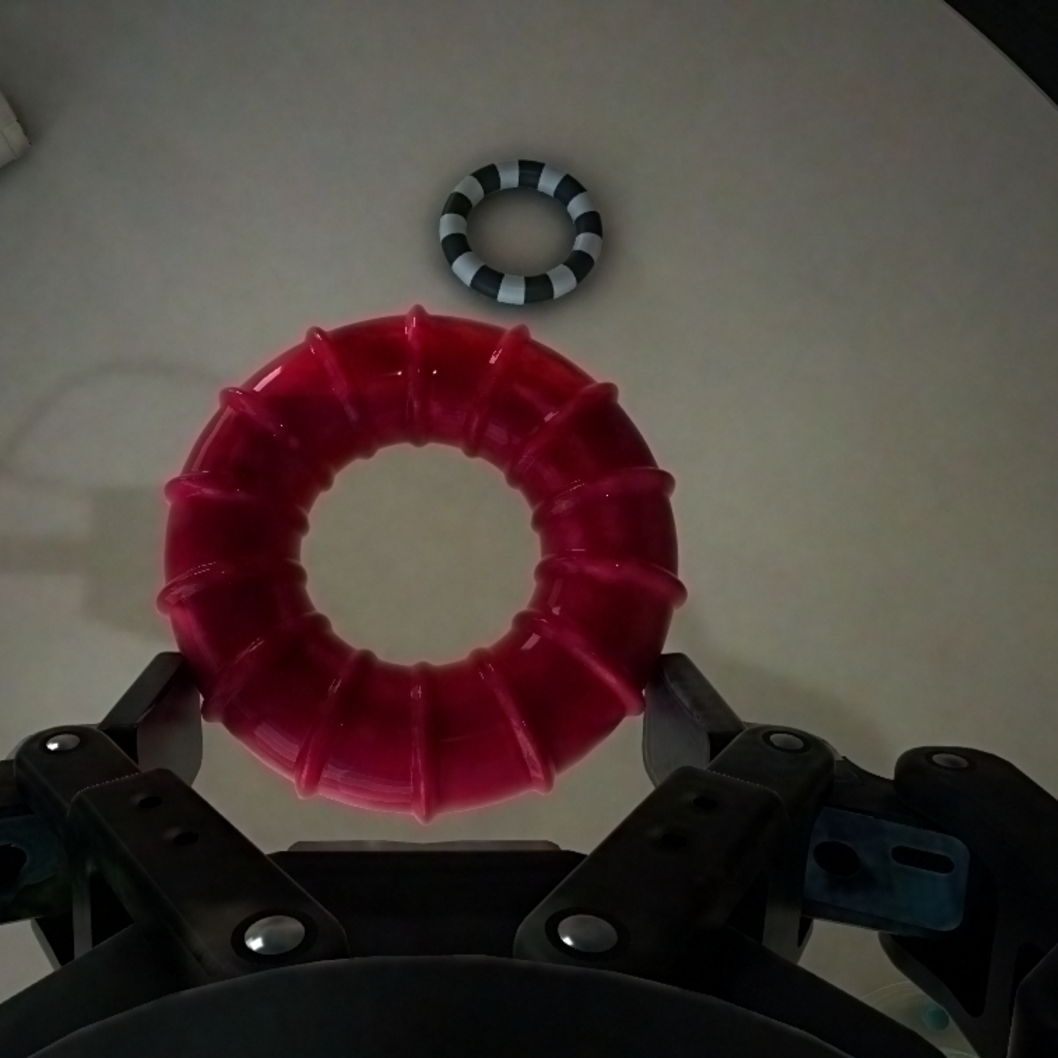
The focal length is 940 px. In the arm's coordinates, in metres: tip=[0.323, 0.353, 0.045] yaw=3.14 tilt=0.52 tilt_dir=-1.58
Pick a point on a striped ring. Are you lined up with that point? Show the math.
Striped ring: pixel (580, 253)
Going straight down, the gripper lands at: (418, 743)
Error right in the picture ≈ 0.060 m
Error up in the picture ≈ 0.175 m
Picture right, in the arm's axes = (cos(yaw), sin(yaw)) = (cos(3.14), sin(3.14)) = (-1.000, 0.002)
Picture up, in the arm's axes = (-sin(yaw), cos(yaw)) = (-0.002, -1.000)
Move = error right × picture right + error up × picture up = 0.060 × (-1.000, 0.002) + 0.175 × (-0.002, -1.000) = (-0.060, -0.175) m
New position = tip + move = (0.323, 0.353) + (-0.060, -0.175) = (0.263, 0.178) m
Distance to move = √((-0.060)² + (-0.175)²) = 0.185 m
Lined up (within 0.02 m)? 0.185 ≥ 0.02, so no
